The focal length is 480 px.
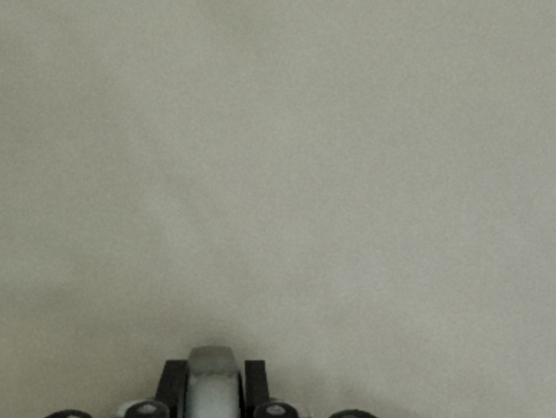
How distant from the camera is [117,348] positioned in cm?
21.1

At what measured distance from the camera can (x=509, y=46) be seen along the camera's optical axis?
30.4 cm

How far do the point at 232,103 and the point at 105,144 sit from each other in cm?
7.2

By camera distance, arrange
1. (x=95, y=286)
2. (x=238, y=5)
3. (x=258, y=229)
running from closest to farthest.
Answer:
1. (x=95, y=286)
2. (x=258, y=229)
3. (x=238, y=5)

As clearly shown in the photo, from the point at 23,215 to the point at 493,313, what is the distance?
0.233 metres

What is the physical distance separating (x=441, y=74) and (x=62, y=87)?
21.4 centimetres

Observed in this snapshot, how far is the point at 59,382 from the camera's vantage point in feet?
0.663

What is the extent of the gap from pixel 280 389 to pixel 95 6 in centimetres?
23.6

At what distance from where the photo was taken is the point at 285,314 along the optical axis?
8.94 inches

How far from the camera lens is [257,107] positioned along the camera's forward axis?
267 millimetres

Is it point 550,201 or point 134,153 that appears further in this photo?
point 550,201

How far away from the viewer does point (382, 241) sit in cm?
24.7

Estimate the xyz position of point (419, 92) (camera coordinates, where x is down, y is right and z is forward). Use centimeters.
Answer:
(-6.5, 7.9, 28.4)

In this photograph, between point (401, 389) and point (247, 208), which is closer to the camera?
point (401, 389)

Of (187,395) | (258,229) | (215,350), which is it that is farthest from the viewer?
(258,229)

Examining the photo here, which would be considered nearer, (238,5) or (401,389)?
(401,389)

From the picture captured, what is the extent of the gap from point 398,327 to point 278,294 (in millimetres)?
58

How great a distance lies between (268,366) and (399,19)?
21.7cm

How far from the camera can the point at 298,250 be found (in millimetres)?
240

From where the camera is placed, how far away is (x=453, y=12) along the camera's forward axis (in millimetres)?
309

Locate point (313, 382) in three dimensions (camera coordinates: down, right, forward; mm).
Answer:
(78, 15, 218)

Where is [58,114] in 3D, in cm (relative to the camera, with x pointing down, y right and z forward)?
(-5.1, -11.8, 24.9)

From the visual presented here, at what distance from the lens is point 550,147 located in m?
0.281
